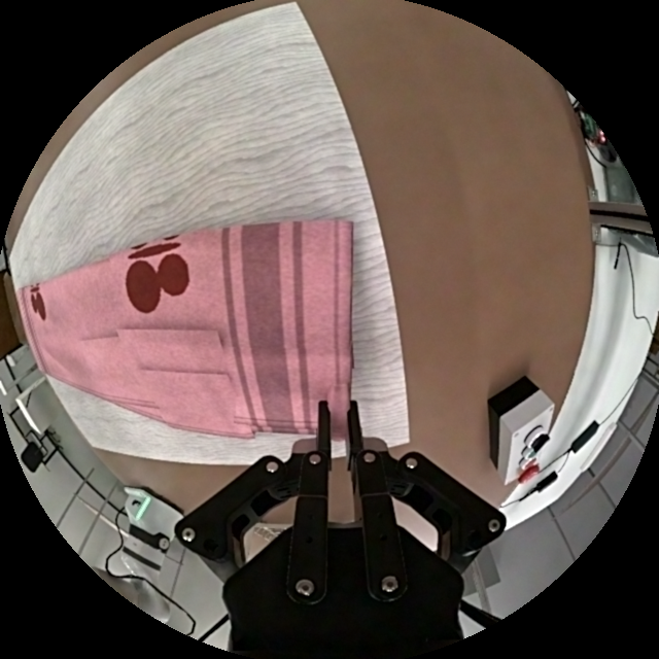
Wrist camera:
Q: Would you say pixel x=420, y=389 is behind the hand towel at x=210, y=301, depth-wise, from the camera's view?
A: Yes.
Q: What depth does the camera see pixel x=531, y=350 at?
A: 221 mm.
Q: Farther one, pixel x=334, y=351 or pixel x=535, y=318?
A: Pixel x=535, y=318.
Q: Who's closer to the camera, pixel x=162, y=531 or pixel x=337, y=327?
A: Pixel x=337, y=327.
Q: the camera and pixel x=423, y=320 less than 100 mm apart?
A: No.
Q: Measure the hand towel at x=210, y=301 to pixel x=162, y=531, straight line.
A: 686 mm.
